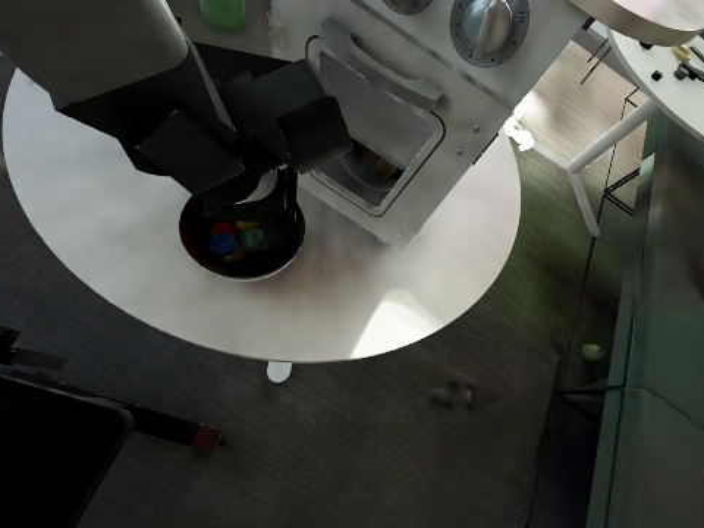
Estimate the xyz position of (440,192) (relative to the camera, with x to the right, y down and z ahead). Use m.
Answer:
(0.112, -0.088, 0.380)

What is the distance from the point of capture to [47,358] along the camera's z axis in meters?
0.504

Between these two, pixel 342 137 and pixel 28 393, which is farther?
pixel 28 393

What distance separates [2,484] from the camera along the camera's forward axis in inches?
12.54

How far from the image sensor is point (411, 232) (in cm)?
47.2

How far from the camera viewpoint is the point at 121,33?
12.5 cm

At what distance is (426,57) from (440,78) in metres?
0.021

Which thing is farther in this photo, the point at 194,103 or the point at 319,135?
the point at 319,135

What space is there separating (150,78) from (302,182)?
38.8 cm

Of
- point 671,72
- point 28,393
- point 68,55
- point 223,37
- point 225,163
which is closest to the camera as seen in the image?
point 68,55

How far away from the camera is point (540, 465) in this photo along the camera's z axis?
1216 mm

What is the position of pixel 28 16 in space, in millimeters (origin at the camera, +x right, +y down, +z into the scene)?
(-103, -80, 115)

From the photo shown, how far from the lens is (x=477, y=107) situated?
0.278 meters

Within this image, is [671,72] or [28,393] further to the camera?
[671,72]

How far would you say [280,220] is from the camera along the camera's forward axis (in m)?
0.363

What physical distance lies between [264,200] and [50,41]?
8.66 inches

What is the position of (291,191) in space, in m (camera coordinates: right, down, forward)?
(-0.063, -0.080, 0.359)

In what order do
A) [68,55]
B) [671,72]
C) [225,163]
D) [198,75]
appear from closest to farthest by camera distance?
1. [68,55]
2. [198,75]
3. [225,163]
4. [671,72]

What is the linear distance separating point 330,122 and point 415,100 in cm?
10.3

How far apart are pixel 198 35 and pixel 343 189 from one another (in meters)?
0.278

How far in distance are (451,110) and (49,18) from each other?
0.273 m

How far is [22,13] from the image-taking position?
11.4cm

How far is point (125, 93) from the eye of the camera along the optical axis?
0.144 meters
